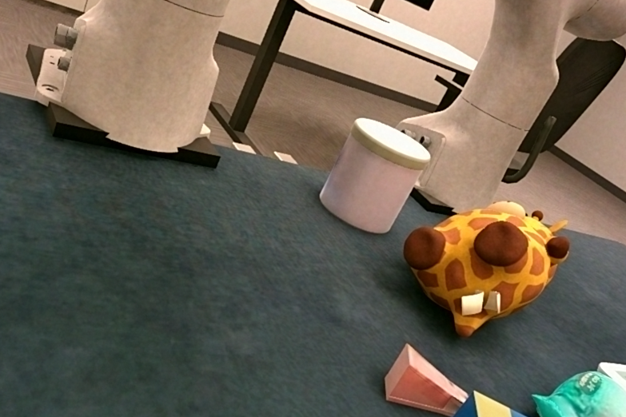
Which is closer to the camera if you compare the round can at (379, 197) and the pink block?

The pink block is nearer.

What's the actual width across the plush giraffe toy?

Probably around 102 mm.

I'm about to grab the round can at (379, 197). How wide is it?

Around 90 mm, I'd say.

